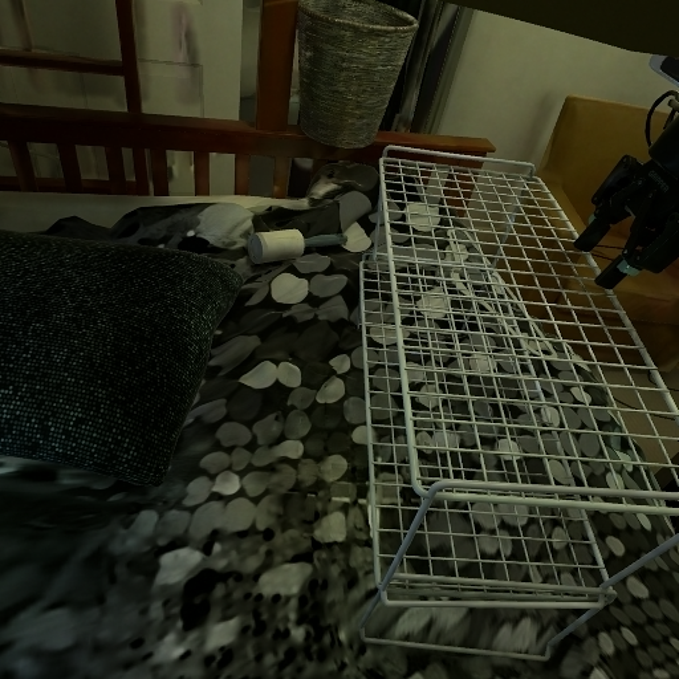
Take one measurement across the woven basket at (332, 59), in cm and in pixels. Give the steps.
Real size ≈ 22.3 cm
Edges: (299, 74), (399, 74)
Apparent size = 399 - 299 = 100 px
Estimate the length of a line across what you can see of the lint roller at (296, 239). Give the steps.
Real size ≈ 5.6 cm
Edges: (295, 229), (299, 256)
Apparent size = sqrt((299 - 295)^2 + (256 - 229)^2) = 27 px
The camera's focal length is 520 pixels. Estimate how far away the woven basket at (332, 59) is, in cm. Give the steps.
Distance = focal length * real size / apparent size = 520 * 22.3 / 100 = 116.0 cm
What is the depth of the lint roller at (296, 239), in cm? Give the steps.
Distance = focal length * real size / apparent size = 520 * 5.6 / 27 = 107.9 cm
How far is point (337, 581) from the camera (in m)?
0.655
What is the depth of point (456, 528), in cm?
72.7
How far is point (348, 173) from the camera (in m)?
1.303
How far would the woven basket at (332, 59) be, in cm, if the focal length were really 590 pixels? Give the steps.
Distance = focal length * real size / apparent size = 590 * 22.3 / 100 = 131.6 cm
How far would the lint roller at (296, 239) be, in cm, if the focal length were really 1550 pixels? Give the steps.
Distance = focal length * real size / apparent size = 1550 * 5.6 / 27 = 321.5 cm
